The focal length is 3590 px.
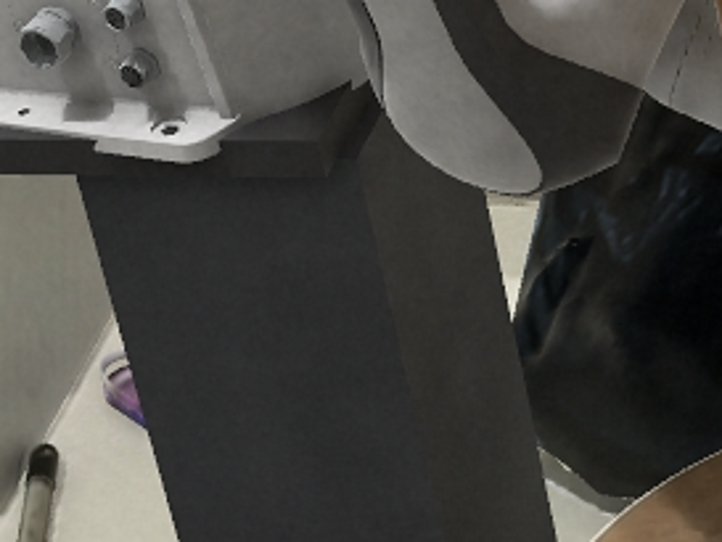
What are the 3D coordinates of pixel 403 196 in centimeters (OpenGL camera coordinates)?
(2.0, 3.4, -165.7)

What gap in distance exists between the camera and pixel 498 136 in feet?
4.143

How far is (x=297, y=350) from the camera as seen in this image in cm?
167.6

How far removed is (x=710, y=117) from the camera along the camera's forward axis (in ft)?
4.545

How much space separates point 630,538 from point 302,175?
0.336 m

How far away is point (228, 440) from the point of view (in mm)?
1723

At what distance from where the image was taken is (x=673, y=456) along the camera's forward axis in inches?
99.01

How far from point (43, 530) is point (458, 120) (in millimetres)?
1500

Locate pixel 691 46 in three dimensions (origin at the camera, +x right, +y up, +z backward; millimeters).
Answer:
(126, 85, -1361)

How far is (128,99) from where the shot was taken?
5.344 feet

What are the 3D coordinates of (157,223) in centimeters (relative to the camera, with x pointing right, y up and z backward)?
(-9.4, 2.2, -165.6)

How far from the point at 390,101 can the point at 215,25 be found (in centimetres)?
30.7

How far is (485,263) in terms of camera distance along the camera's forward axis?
1.769 metres

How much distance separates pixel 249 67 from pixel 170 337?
0.532 ft

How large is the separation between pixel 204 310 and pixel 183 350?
0.029m

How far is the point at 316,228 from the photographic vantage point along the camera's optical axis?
1.630 metres

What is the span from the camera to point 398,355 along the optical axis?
1.659 metres
